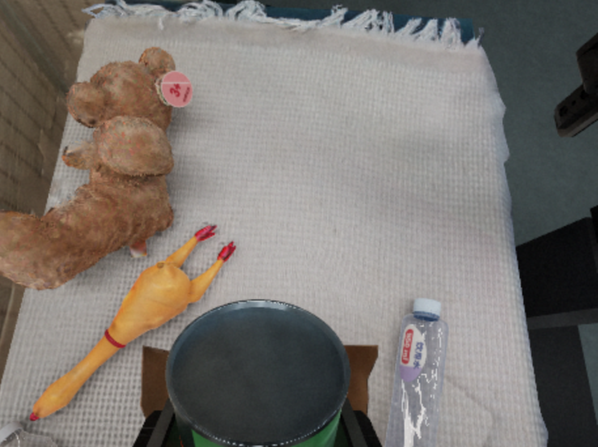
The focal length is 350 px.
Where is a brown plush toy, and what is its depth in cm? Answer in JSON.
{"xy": [138, 130], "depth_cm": 37.1}
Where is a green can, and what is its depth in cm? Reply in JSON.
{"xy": [246, 392], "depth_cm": 11.9}
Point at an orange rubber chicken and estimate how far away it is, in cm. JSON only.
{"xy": [156, 292], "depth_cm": 43.6}
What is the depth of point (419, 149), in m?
0.569
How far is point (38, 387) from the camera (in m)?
0.461
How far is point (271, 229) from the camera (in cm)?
52.7
